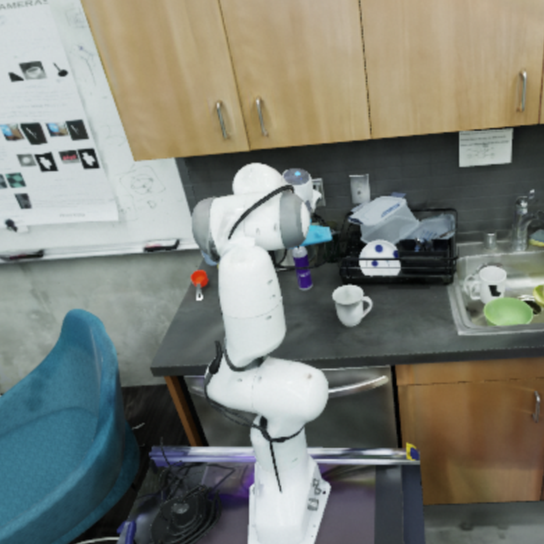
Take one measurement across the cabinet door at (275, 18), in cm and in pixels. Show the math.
True span ≈ 34.1 cm
Edge pixels: (224, 23), (360, 11)
Span in the image = √((360 − 224)² + (23 − 11)²) = 137 px
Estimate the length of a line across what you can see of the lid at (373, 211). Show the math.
True span ≈ 20.4 cm
Edge pixels: (348, 220), (406, 201)
Span in the image = √((406 − 348)² + (220 − 201)²) = 61 px
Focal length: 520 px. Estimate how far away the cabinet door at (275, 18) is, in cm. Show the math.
Depth = focal length × true span / span in the image = 520 × 34.1 / 137 = 129.4 cm
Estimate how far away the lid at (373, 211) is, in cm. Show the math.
Depth = focal length × true span / span in the image = 520 × 20.4 / 61 = 173.9 cm
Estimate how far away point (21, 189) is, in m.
2.050
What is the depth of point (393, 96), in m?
1.386
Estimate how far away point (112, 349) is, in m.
1.663
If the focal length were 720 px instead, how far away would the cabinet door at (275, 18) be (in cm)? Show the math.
Depth = focal length × true span / span in the image = 720 × 34.1 / 137 = 179.2 cm
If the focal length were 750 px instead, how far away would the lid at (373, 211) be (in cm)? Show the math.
Depth = focal length × true span / span in the image = 750 × 20.4 / 61 = 250.8 cm
